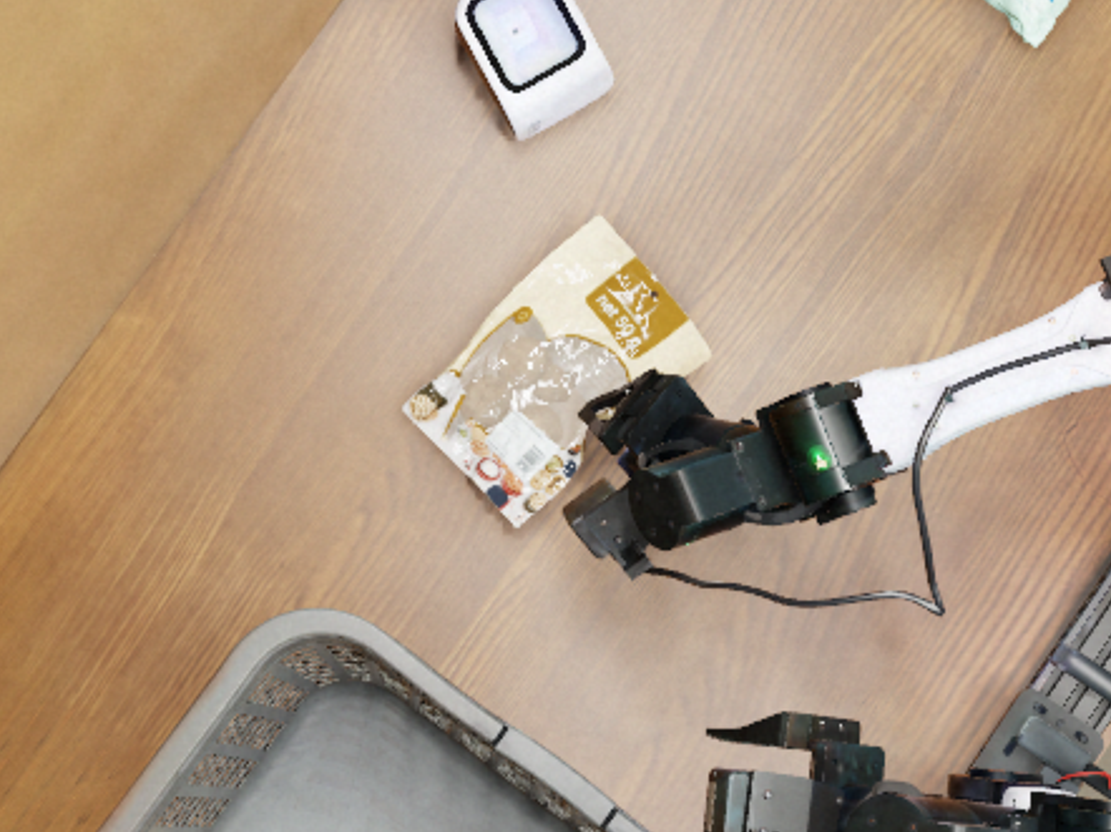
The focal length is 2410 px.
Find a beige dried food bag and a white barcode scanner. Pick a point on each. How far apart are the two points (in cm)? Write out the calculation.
Beige dried food bag: pixel (554, 350), depth ≈ 187.2 cm
White barcode scanner: pixel (501, 36), depth ≈ 191.7 cm
Offset across the image ≈ 25.0 cm
Depth offset = 191.7 - 187.2 = 4.5 cm
Distance = sqrt(offset across the image^2 + depth offset^2) = sqrt(25.0^2 + 4.5^2) = 25.4 cm
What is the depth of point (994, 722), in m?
1.819
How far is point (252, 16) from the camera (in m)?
1.748
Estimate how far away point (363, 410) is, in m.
1.910
